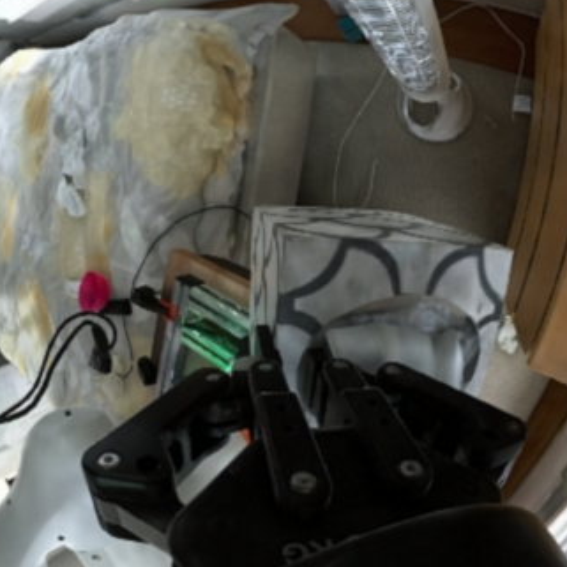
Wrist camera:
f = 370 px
(1) Hey, which is nearer the camera, the pink bowl @ [99, 288] or the spot at [362, 101]?
Solution: pink bowl @ [99, 288]
(2) Depth of the spot at [90, 394] from the viewer, in cm? Just the number.
Solution: 110.7
(3) How far back from the lens is the spot at [514, 488], in cm? Just the number.
Solution: 113.6
